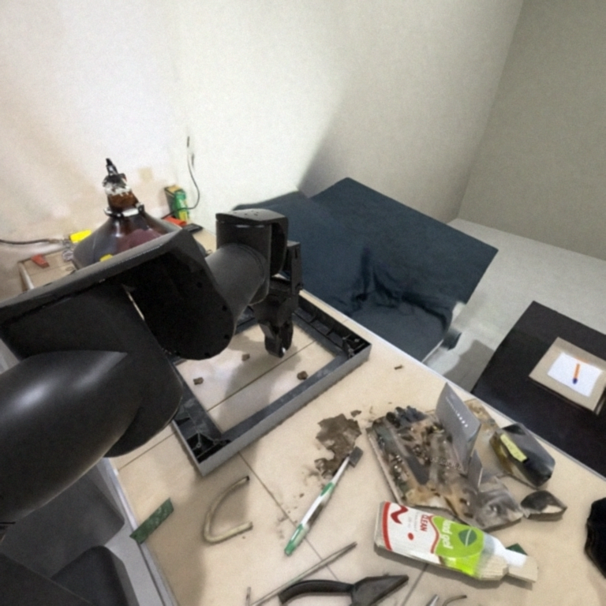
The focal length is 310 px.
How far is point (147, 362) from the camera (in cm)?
22.6
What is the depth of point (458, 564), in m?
0.38
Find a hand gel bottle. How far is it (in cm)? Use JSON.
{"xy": [454, 555], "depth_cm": 38.4}
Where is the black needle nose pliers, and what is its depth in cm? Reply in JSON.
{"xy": [372, 590], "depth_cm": 37.8}
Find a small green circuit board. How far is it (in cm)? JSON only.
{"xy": [156, 518], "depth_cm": 44.4}
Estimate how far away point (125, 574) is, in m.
0.93
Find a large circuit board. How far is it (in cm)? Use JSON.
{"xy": [411, 453], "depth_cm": 50.7}
